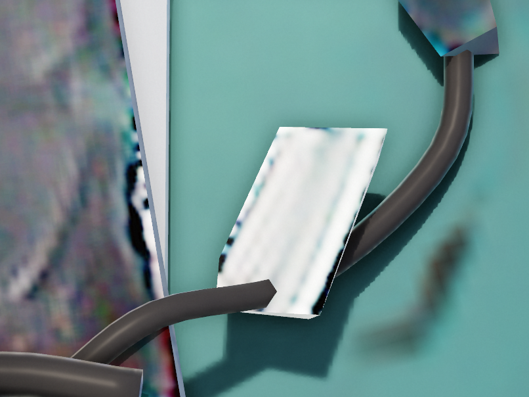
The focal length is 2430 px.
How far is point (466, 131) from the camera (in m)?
0.45
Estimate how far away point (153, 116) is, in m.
0.45
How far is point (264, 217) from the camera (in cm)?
43.9
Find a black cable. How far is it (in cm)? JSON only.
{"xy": [308, 188], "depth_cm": 43.8}
